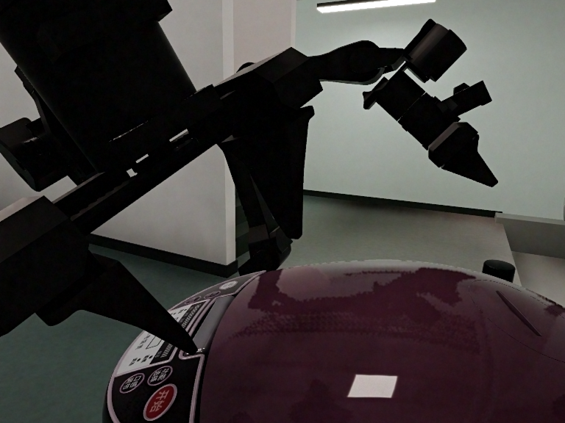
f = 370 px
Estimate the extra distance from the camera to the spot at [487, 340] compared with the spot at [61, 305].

By about 3.9 in.

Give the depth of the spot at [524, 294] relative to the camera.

The camera is 11.3 in from the spot at [524, 294].

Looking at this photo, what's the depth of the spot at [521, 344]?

Looks like 8.5 in.

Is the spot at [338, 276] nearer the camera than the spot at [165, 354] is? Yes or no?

No.

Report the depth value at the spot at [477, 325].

I'd estimate 9.2 in.

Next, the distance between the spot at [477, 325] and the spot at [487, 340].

I'd say 0.6 in.

